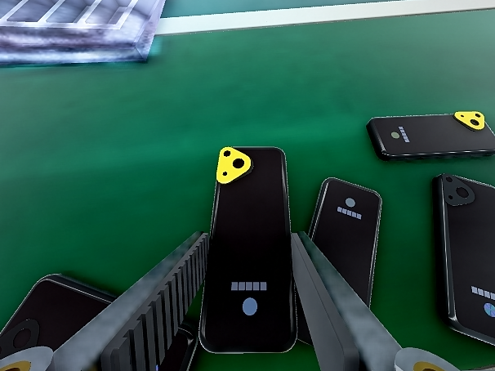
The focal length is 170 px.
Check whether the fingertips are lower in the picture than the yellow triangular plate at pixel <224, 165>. yes
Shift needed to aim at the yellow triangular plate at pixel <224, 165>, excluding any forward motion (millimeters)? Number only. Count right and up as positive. [-18, 47]
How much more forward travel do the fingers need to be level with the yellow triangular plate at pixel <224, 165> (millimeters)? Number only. 21
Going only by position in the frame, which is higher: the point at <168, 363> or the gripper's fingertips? the gripper's fingertips
